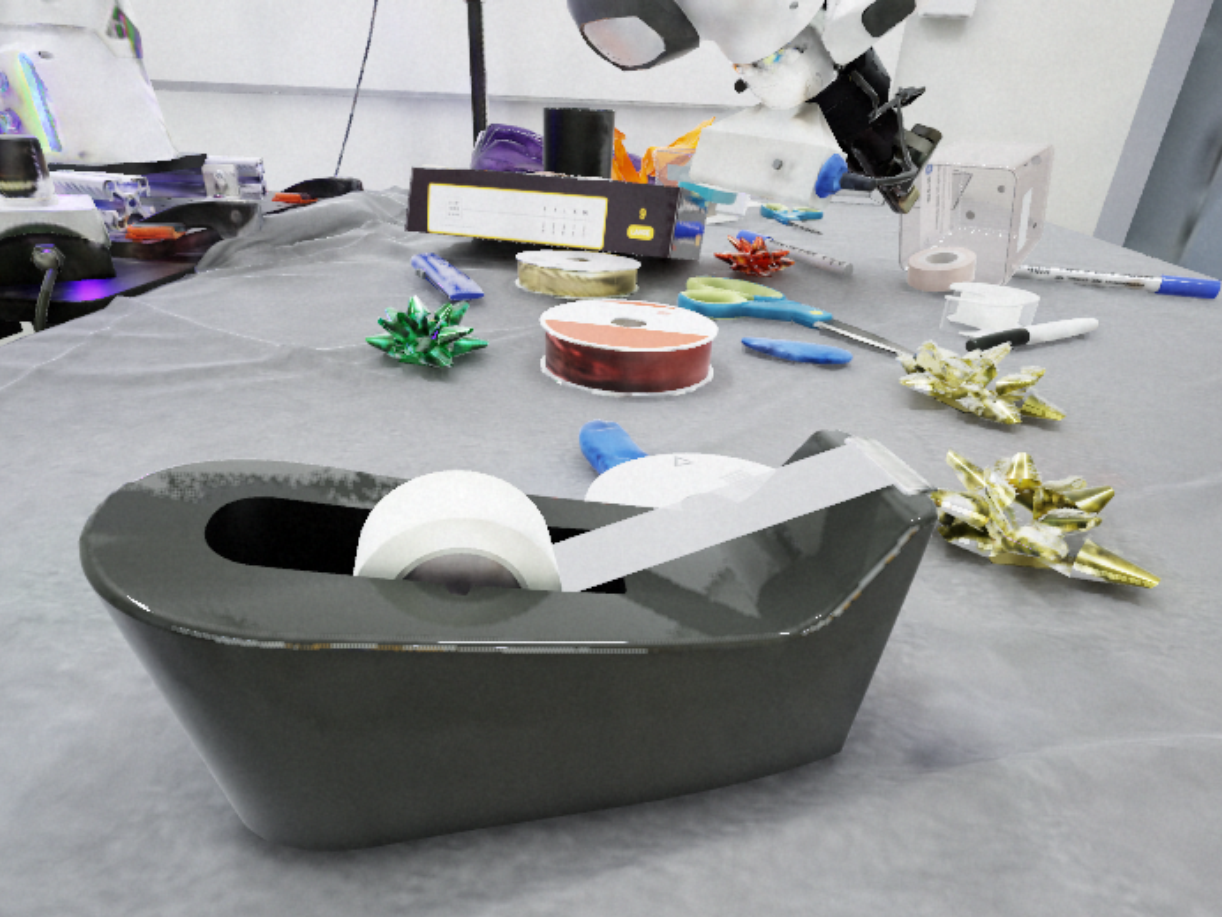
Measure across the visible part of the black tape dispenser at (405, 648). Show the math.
Actual size ≈ 13.8 cm
Endpoints: (139, 662), (895, 624)
Size in pixels = √((895 − 139)² + (662 − 624)²) = 757 px
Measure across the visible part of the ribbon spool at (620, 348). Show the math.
Actual size ≈ 8.9 cm
Endpoints: (545, 348), (711, 348)
Size in pixels = 711 − 545 = 166 px
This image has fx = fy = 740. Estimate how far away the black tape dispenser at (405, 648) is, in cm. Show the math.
Distance from the camera = focal length × actual size / size in pixels = 740 × 13.8 / 757 = 13.5 cm
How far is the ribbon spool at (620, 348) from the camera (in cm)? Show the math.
Distance from the camera = focal length × actual size / size in pixels = 740 × 8.9 / 166 = 39.7 cm
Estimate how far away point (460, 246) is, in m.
0.725
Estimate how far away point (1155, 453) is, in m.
0.349
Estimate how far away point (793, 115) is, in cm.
52.6
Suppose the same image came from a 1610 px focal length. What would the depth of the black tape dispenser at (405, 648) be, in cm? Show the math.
Distance from the camera = focal length × actual size / size in pixels = 1610 × 13.8 / 757 = 29.4 cm
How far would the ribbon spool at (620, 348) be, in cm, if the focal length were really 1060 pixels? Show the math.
Distance from the camera = focal length × actual size / size in pixels = 1060 × 8.9 / 166 = 56.8 cm
